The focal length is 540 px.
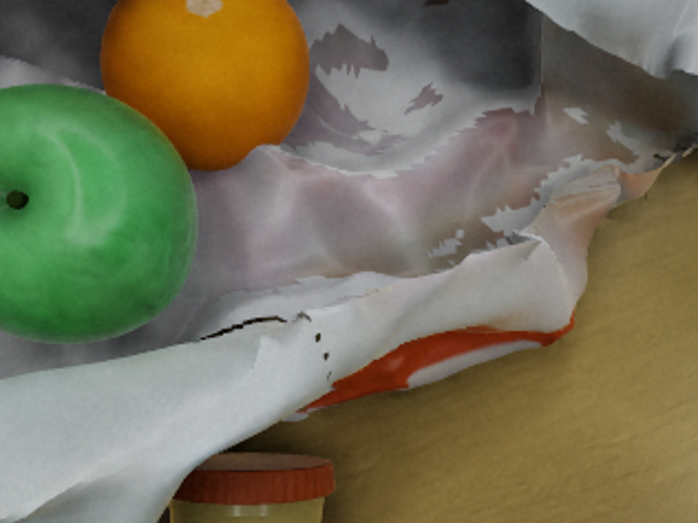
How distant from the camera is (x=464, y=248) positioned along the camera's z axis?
21.4 centimetres

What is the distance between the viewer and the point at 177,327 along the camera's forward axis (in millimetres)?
188

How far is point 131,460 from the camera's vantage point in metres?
0.090

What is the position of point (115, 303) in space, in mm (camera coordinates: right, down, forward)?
(-64, 12, 136)

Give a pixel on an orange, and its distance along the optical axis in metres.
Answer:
(252, 67), 0.174 metres

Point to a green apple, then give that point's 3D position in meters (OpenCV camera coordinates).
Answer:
(43,186), at (-0.080, -0.019, 0.129)

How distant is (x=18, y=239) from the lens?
4.93 inches

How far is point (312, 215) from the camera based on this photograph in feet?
0.658

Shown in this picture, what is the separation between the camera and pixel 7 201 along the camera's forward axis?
0.130 m

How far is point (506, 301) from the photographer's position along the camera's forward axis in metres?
0.160

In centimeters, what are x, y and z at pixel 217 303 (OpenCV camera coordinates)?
(-5.1, 1.6, 19.2)

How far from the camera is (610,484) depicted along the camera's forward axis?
19.3 cm

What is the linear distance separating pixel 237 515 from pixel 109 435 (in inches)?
2.00

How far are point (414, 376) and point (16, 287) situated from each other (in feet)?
0.408
